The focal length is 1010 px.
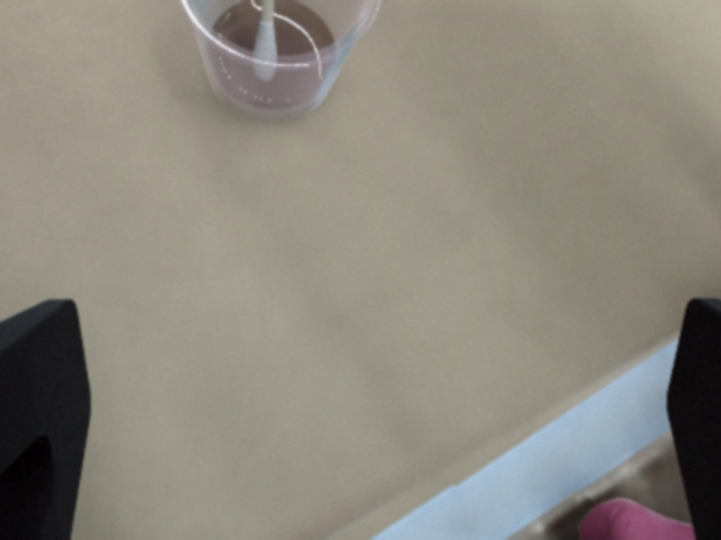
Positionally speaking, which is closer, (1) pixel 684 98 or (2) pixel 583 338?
(2) pixel 583 338

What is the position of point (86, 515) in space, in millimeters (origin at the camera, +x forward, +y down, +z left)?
(180, 44, 49)

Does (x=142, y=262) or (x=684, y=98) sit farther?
(x=684, y=98)

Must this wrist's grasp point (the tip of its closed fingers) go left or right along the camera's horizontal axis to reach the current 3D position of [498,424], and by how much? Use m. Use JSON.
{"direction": "right", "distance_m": 0.025}

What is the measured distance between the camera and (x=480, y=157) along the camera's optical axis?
21.5cm

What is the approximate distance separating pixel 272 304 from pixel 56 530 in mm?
106

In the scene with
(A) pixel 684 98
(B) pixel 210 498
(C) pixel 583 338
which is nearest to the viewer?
(B) pixel 210 498

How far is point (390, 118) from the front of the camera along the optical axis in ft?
0.705

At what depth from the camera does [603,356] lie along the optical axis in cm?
20.3

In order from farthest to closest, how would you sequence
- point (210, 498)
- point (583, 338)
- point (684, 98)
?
point (684, 98)
point (583, 338)
point (210, 498)

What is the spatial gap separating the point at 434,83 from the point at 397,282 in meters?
0.047

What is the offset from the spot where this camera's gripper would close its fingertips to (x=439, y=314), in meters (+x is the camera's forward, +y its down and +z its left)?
(0.096, 0.001, -0.014)

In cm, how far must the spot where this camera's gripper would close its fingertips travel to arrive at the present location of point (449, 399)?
9.3

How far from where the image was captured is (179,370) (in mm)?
191

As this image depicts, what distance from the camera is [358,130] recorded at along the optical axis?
0.213 meters

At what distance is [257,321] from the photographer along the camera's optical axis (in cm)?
19.6

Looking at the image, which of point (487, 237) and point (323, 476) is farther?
point (487, 237)

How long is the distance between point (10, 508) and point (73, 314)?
20mm

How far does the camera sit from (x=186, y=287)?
19.6 centimetres

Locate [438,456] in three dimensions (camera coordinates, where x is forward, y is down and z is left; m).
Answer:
(0.192, 0.035, -0.015)

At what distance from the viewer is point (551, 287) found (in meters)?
0.207

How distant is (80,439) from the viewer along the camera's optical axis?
10.3 centimetres

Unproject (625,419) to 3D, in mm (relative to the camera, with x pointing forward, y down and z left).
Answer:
(200, 29, -52)

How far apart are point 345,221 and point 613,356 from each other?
2.37 inches

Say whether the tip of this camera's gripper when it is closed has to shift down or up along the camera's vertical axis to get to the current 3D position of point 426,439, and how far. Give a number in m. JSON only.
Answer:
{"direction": "down", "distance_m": 0.024}

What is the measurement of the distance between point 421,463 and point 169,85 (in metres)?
0.093

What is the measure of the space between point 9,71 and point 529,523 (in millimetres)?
138
